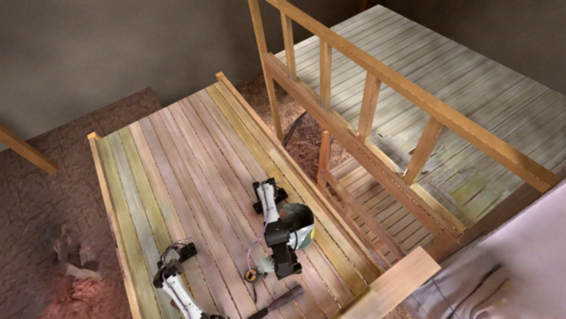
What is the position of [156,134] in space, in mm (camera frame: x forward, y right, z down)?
(1973, -917, -179)

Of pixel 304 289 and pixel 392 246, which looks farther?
pixel 392 246

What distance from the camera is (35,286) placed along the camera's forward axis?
2.09 m

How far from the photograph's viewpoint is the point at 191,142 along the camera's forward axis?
188.0 cm

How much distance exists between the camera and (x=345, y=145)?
181.7cm

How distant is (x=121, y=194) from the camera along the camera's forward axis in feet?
5.58

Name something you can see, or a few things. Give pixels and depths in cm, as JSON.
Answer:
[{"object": "chisel", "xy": [297, 293], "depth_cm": 122.3}]

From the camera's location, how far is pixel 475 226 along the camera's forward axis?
1.16 metres

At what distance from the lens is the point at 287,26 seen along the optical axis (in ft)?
5.54

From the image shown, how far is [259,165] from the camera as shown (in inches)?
66.87

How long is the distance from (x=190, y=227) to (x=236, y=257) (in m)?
0.33

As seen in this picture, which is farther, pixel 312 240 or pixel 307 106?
pixel 307 106

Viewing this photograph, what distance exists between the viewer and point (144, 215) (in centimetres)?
159.5

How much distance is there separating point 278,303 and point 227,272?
302 mm

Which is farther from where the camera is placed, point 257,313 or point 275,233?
point 257,313

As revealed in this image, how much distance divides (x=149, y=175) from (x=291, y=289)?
3.780 feet

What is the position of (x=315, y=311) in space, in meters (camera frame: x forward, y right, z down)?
(1.211, 0.146, 0.675)

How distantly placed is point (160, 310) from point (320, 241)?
83.4cm
